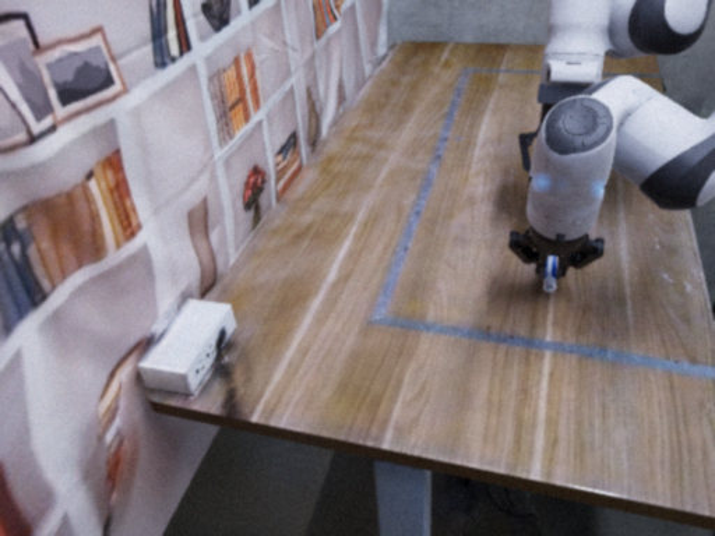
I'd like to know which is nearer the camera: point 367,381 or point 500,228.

point 367,381

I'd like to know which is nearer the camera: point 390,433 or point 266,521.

point 390,433

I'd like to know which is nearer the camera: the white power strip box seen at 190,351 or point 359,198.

the white power strip box seen at 190,351

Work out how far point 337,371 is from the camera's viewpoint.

859 millimetres

